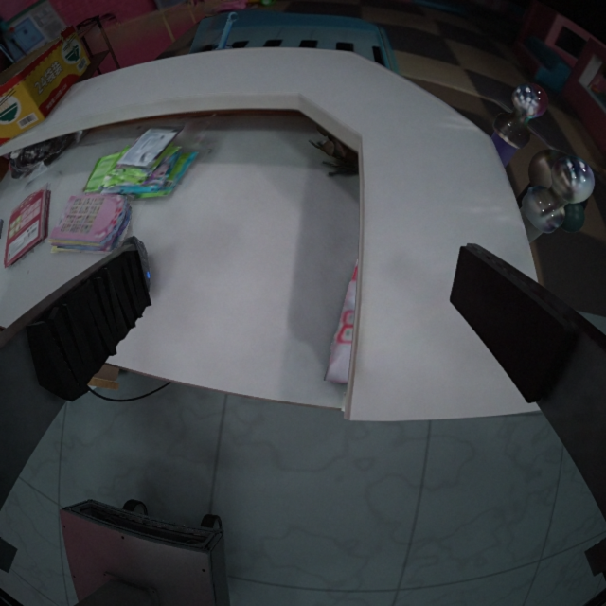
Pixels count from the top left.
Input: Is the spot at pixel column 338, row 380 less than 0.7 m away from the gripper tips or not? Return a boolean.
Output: true
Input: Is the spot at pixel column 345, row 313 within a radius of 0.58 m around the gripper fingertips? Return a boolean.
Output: true
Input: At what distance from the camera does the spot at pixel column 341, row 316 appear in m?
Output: approximately 0.404 m
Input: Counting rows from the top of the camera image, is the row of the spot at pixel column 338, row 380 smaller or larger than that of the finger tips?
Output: larger
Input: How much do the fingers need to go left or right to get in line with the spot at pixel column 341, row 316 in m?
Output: 0.053 m to the right
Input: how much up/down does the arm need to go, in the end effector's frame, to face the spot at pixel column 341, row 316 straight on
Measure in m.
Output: 0.175 m down
